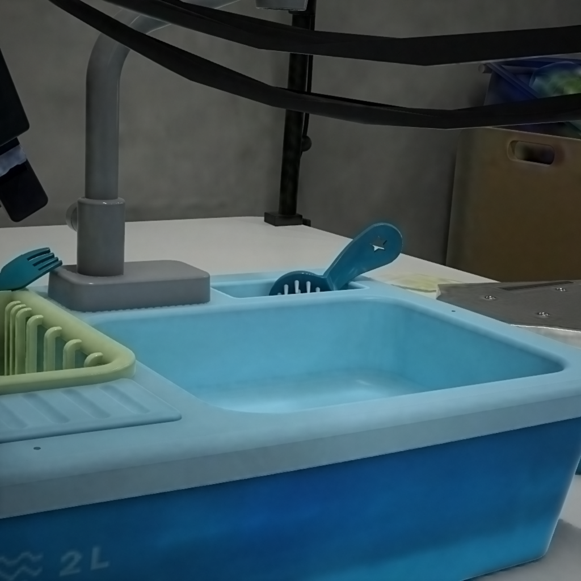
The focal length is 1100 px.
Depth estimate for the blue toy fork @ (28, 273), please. Depth: 59.2 cm.
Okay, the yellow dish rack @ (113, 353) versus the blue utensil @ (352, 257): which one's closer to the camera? The yellow dish rack is nearer the lens.
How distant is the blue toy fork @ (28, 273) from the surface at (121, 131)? Around 85.7 cm, point to point.
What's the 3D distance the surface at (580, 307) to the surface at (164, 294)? They're about 52.9 cm apart.
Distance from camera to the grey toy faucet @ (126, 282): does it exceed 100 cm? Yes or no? No.
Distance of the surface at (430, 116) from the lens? About 24.5 cm from the camera.
